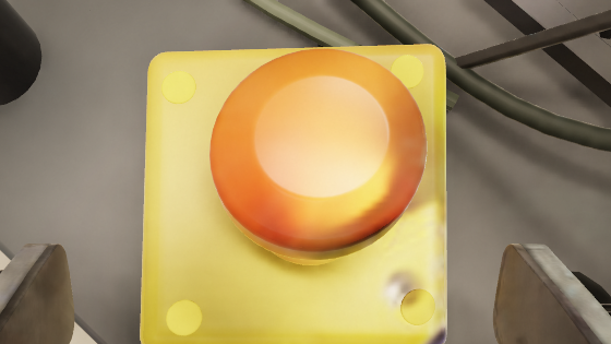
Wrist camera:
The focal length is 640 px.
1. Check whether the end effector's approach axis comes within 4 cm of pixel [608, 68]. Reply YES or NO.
NO
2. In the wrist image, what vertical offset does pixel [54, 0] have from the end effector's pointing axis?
up 4.4 cm
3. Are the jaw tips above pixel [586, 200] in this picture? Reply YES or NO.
NO
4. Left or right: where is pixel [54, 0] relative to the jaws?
left
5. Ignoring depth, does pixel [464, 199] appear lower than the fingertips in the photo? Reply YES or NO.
NO
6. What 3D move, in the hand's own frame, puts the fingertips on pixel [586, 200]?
right 9.6 cm; down 1.2 cm; forward 5.9 cm
